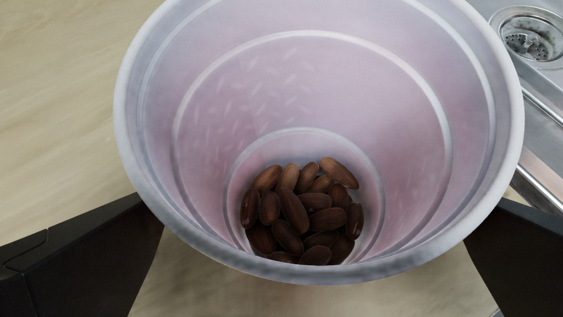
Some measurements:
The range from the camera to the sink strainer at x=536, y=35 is 499 mm.
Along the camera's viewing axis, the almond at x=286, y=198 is 169 mm out.
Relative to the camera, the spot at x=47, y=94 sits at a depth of 240 mm.
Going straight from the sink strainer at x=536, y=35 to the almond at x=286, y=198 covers 521 mm.
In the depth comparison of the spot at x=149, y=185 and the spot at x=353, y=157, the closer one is the spot at x=149, y=185.
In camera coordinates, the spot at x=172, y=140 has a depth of 108 mm.
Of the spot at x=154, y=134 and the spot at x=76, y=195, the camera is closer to the spot at x=154, y=134.
